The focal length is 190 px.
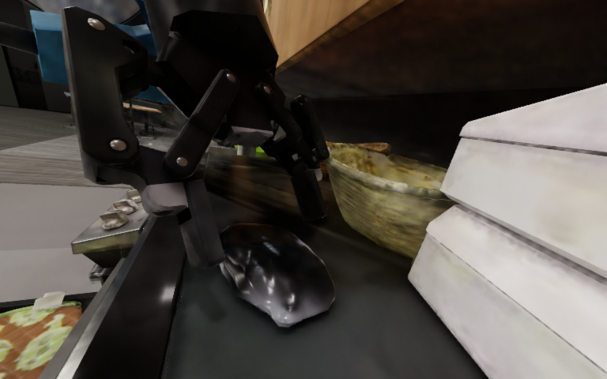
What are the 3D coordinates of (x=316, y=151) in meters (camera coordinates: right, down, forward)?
(0.011, -0.032, 0.162)

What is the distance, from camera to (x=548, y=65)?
0.664 ft

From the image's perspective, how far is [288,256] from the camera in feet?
0.402

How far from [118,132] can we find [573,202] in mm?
157

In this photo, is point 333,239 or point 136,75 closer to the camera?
point 136,75

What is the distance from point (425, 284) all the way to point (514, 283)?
48mm

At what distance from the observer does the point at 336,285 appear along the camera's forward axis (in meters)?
0.123

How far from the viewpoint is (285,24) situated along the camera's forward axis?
39.4cm

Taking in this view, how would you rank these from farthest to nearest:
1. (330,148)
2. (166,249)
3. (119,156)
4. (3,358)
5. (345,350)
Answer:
(3,358), (330,148), (166,249), (345,350), (119,156)

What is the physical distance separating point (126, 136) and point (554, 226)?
0.510 ft

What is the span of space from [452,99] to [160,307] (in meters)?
0.500

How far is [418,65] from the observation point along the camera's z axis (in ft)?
0.904

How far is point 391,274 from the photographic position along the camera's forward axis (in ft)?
0.470

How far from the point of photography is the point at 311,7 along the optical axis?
0.886 feet

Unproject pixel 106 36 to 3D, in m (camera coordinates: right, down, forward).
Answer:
(-0.073, -0.057, 0.071)

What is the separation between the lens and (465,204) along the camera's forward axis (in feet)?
0.340
